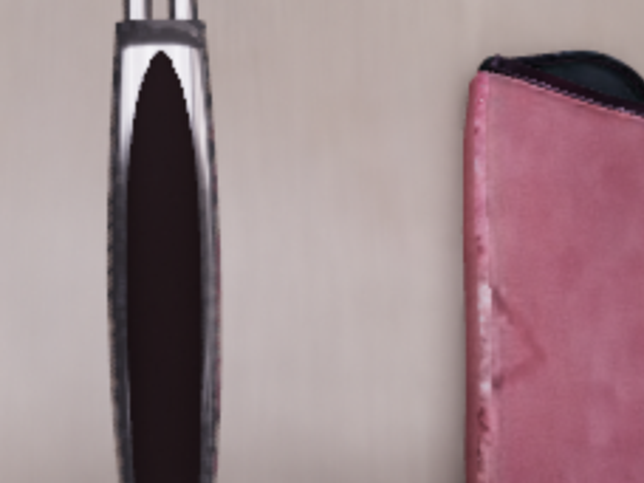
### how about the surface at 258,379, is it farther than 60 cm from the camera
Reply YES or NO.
NO

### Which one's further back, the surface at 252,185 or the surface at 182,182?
That's the surface at 252,185.

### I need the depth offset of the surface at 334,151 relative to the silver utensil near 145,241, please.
By about 22.8 cm.

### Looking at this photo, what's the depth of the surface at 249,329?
I'd say 27.2 cm.

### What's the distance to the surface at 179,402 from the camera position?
8.1 cm, roughly.

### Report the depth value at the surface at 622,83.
Estimated at 35.1 cm.

